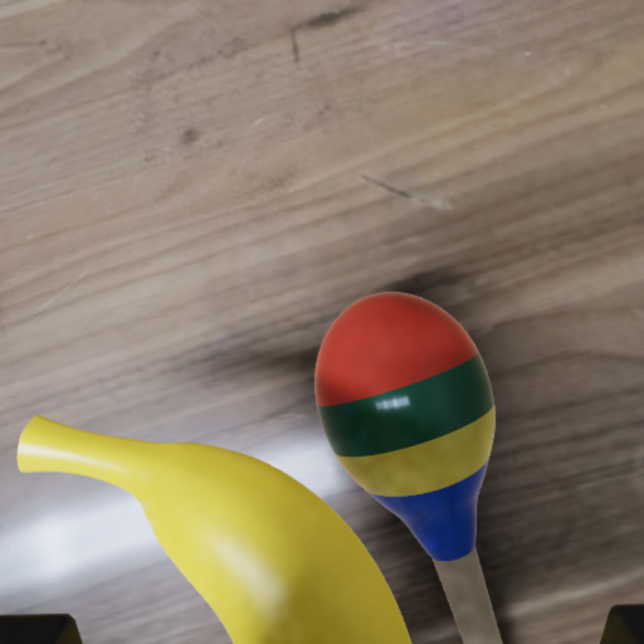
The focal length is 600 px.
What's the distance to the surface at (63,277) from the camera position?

23.1 cm

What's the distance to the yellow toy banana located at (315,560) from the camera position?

12.2 cm

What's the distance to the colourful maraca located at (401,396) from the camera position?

17.1 cm

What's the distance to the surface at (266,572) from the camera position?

12.0 cm

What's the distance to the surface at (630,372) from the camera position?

23.0 cm

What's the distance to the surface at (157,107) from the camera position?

23.7 cm

